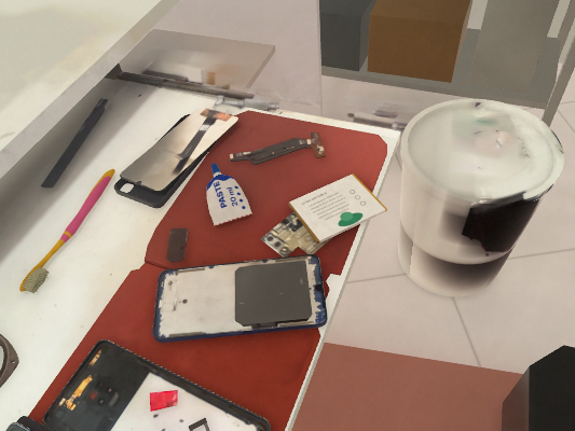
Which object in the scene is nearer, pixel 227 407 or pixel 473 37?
pixel 227 407

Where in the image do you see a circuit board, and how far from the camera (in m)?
(286, 241), 0.513 m

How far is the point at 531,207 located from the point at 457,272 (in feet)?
0.84

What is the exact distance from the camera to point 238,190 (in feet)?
1.80

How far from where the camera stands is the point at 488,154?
1.11 meters

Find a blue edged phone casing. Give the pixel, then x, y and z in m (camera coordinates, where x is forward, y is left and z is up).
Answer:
(250, 294), at (0.469, 0.035, -0.075)

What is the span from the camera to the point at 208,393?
41.7 cm

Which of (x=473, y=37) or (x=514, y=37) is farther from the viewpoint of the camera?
(x=473, y=37)

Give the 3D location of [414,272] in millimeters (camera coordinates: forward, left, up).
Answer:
(1353, -343, -153)

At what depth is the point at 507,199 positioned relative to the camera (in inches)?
39.91

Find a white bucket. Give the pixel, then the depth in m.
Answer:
(501, 152), 1.115 m

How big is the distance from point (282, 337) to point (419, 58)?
4.959ft

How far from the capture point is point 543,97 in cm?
167.1

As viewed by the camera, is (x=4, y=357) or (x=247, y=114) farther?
(x=247, y=114)

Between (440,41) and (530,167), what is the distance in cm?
74.6

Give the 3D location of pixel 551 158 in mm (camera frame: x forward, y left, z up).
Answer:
(1091, -568, 122)

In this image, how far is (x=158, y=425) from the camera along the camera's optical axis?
1.323ft

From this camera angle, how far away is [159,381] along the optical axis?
42.7cm

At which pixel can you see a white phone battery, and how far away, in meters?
(341,198), 0.539 meters

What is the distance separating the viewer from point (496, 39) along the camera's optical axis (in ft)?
5.23

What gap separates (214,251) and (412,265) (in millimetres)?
929
